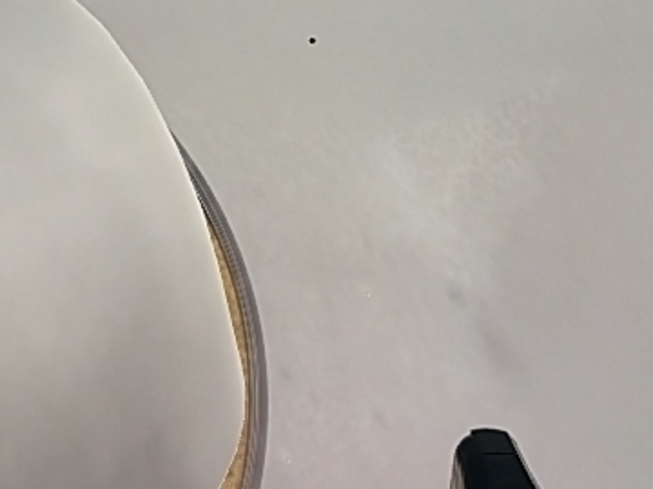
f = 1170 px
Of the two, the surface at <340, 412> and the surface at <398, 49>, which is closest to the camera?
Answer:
the surface at <340, 412>
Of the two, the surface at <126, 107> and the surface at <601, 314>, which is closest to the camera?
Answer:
the surface at <126, 107>
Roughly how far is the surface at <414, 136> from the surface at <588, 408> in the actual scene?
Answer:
79 mm
